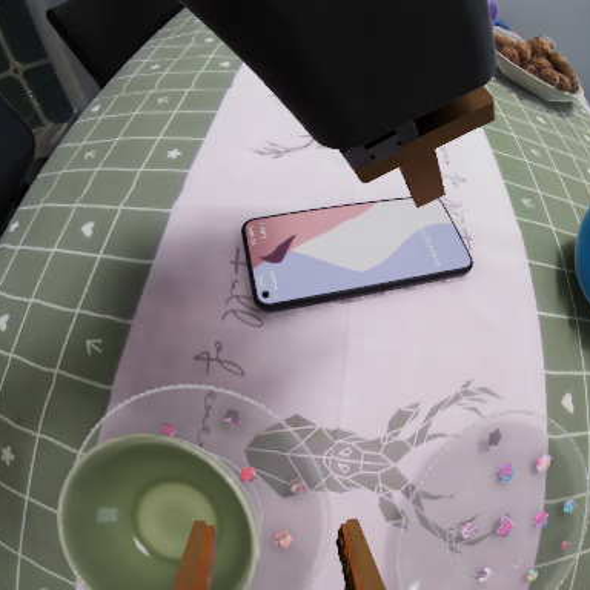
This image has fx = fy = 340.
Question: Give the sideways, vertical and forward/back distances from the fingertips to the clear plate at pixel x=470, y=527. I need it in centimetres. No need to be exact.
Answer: 11 cm to the right, 5 cm down, 3 cm forward

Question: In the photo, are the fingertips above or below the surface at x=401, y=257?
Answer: below

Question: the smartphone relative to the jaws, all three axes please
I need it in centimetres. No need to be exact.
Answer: 6 cm to the right, 9 cm up, 13 cm forward

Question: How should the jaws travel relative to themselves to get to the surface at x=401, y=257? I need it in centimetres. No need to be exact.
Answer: 9 cm to the right, 9 cm up, 13 cm forward

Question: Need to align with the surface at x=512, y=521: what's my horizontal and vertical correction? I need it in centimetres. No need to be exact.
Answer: 14 cm to the right, 5 cm down

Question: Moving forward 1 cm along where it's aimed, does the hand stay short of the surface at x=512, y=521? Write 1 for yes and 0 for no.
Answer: 1

